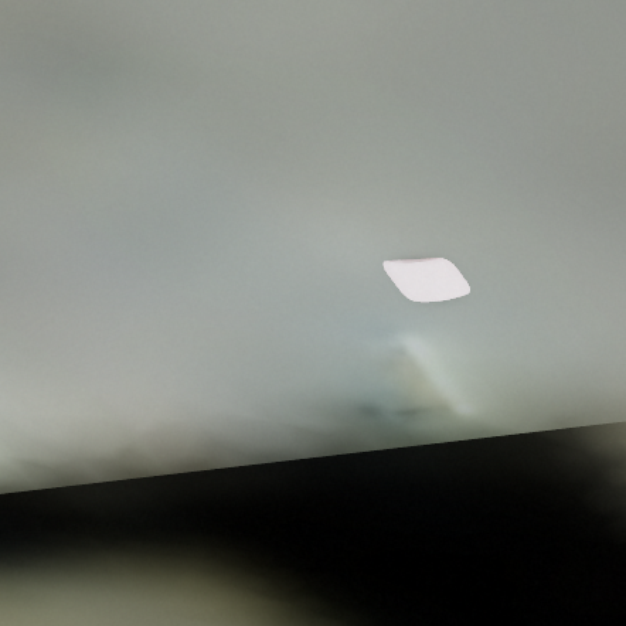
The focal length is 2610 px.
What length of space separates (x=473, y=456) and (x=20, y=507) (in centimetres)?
35.3

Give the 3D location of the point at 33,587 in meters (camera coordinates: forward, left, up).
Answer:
(1.981, 0.212, -0.208)

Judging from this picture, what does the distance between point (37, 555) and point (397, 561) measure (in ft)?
0.898

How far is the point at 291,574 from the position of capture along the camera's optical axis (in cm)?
190.3

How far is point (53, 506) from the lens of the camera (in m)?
1.863

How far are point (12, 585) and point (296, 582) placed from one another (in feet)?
0.749

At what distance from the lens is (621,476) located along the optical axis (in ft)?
5.629

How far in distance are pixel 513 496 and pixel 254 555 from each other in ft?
0.736

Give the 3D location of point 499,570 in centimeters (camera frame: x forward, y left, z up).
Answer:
(185.3, -13.2, -18.2)

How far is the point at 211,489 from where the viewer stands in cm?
180.8

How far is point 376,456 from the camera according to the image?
1738 millimetres

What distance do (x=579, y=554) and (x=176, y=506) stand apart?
11.16 inches

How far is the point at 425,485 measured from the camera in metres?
1.761

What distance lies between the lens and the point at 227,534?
6.114ft

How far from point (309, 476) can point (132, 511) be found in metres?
0.152

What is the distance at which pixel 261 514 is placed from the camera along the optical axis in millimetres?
1830

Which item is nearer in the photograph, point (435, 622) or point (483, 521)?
point (483, 521)

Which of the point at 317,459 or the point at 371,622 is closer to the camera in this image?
the point at 317,459

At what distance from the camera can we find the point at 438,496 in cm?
177.2

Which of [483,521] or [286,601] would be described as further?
[286,601]

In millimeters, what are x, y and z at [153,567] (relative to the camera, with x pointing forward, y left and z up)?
(1924, 117, -187)
